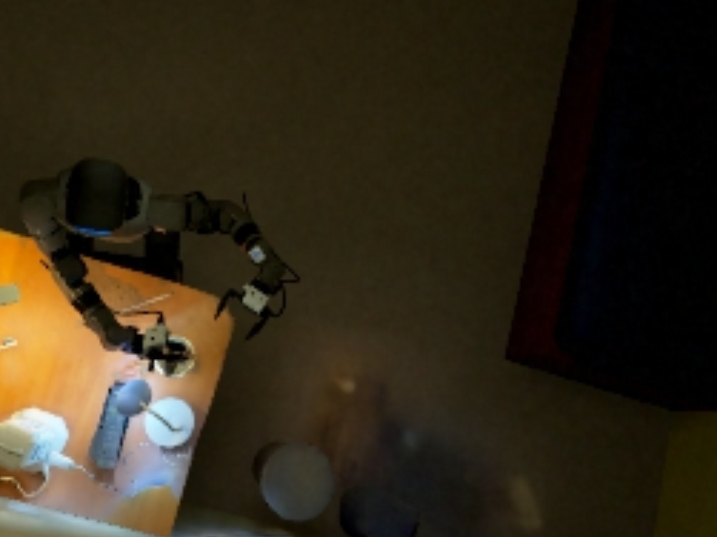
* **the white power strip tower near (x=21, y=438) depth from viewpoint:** 1.31 m
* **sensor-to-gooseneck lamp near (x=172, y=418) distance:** 1.61 m
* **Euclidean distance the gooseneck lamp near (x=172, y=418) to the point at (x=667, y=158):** 2.00 m
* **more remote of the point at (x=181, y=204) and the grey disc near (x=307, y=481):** The grey disc near (x=307, y=481)
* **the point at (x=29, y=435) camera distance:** 1.32 m
